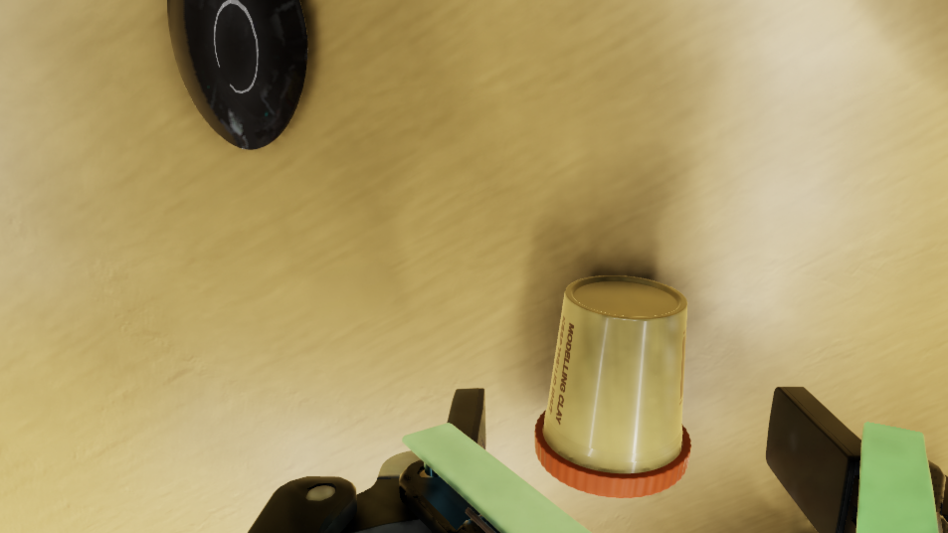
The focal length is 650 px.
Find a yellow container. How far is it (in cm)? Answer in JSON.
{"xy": [617, 328], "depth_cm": 17.9}
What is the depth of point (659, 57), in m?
0.176
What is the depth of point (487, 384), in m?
0.234
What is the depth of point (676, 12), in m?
0.170
